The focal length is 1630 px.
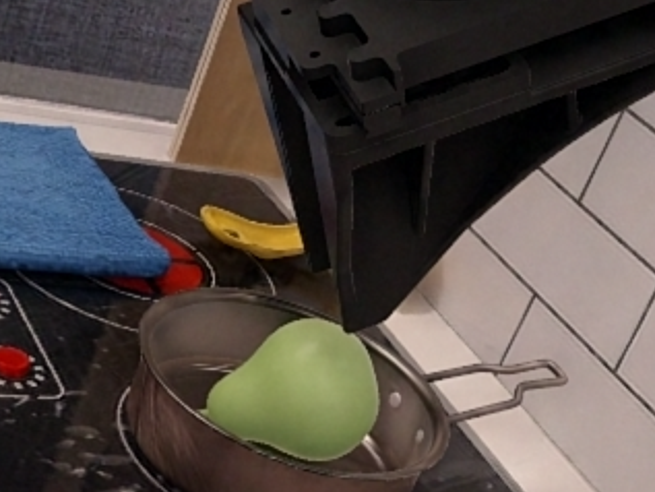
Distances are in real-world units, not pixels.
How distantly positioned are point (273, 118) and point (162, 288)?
14.2cm

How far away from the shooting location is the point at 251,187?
66.7cm

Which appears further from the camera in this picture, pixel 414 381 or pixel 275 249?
pixel 275 249

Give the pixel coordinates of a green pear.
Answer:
(327, 375)

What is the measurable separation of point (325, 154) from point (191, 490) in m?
0.118

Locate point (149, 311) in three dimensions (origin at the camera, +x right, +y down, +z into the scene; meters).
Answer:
(-0.052, 0.019, 0.478)

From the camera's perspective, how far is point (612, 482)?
0.549 metres

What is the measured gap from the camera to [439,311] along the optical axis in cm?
63.5

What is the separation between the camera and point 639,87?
1.304 ft

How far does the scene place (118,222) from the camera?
0.575 meters

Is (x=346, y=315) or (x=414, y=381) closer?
(x=346, y=315)

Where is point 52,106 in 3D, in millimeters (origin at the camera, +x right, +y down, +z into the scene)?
(-115, -59, 678)

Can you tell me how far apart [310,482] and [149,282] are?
0.142 metres

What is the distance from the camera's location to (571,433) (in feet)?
1.863

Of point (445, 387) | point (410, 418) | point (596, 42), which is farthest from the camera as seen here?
point (445, 387)

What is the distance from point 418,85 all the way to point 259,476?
0.122 metres

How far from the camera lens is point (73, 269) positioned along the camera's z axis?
0.539 meters

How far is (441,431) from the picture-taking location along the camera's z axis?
481 millimetres
